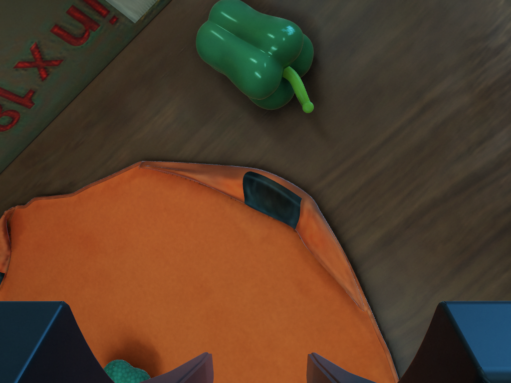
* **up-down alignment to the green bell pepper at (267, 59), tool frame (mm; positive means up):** 66
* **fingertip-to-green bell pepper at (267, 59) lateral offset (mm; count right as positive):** 3
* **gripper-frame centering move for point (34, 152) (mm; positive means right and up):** [-156, -15]
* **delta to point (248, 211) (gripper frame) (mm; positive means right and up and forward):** [-7, -20, 123]
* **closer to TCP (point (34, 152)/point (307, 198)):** point (307, 198)
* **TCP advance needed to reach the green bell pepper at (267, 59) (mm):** 126
